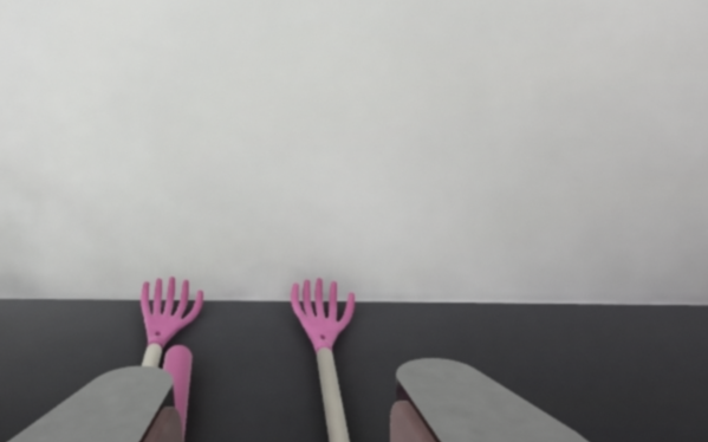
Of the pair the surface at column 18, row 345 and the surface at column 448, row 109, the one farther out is the surface at column 448, row 109.
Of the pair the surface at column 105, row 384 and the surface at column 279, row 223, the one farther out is the surface at column 279, row 223.
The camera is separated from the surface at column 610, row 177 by 385 millimeters.
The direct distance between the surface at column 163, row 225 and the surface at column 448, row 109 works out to 198 millimeters.
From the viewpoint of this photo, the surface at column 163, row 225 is 398 millimeters away.
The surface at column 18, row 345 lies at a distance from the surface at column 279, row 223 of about 172 millimeters.
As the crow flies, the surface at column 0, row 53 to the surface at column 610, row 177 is 384 millimeters.
